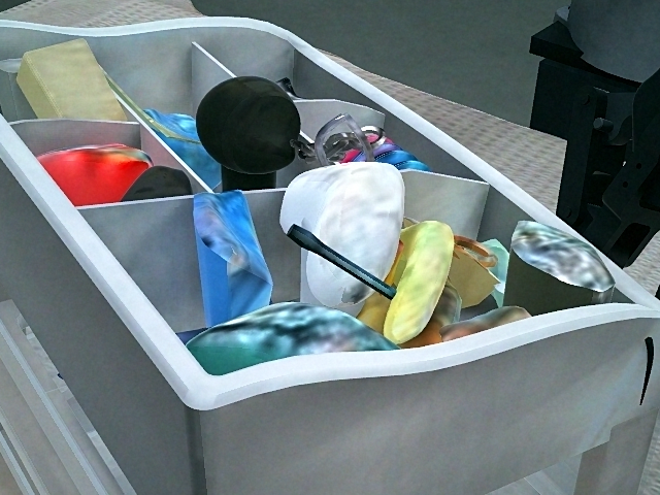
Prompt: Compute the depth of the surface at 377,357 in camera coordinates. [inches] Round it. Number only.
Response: 11

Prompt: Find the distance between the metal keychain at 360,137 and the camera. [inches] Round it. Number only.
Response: 14

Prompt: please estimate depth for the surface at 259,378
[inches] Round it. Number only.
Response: 10

